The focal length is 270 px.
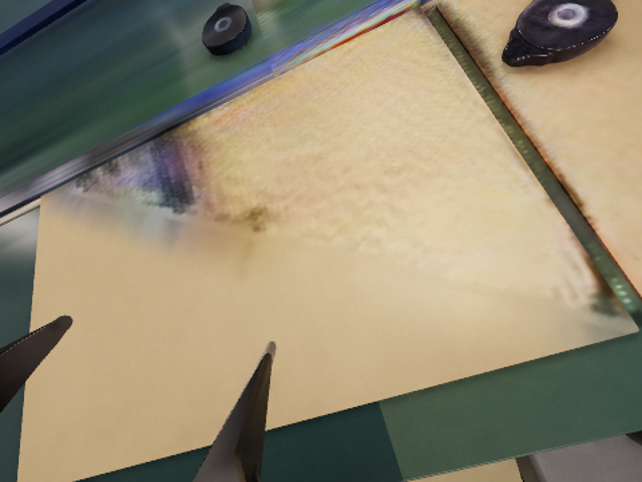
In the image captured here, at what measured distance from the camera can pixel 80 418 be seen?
0.929 feet

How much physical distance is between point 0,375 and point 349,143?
0.27 meters

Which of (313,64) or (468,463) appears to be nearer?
(468,463)

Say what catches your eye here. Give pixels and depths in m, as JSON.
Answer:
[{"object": "tan cardboard sheet", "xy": [383, 189], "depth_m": 0.253}]

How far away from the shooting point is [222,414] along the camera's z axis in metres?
0.24

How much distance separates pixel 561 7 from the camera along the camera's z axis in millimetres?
231

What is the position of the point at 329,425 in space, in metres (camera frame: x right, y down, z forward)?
(0.007, 0.147, 0.217)

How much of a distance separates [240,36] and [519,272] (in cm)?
41.8

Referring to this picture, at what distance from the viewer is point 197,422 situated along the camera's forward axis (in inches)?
9.70

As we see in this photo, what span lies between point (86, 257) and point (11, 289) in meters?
0.13

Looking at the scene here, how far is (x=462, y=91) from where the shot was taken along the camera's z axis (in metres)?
0.26

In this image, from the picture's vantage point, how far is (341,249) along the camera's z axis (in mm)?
250

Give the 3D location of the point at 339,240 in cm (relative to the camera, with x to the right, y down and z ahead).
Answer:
(1.7, -0.1, 25.3)

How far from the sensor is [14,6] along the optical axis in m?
0.63

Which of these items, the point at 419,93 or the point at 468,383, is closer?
the point at 468,383

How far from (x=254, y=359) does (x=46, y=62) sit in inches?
26.87

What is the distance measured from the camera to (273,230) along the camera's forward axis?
276mm

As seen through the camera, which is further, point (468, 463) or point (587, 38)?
point (587, 38)
